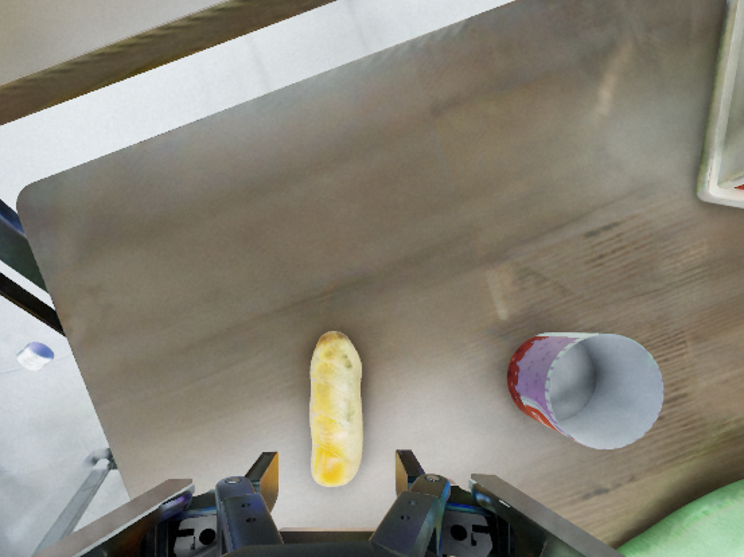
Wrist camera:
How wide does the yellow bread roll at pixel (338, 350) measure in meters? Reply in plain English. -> Looks like 0.034m.
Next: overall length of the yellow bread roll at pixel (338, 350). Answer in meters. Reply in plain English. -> 0.099m, roughly.
